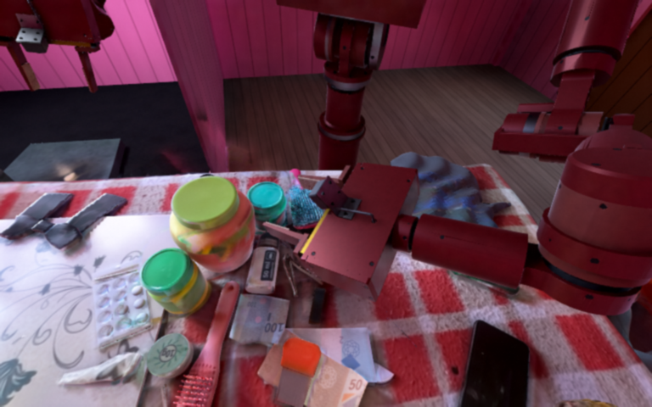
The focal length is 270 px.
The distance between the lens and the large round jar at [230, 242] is 14.4 inches.
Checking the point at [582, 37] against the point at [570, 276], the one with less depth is the point at [570, 276].
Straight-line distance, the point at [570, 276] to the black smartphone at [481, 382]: 9.5 inches.
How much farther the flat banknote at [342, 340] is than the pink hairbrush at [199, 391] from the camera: 2.1 inches.
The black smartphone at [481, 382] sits 13.7 inches from the camera.
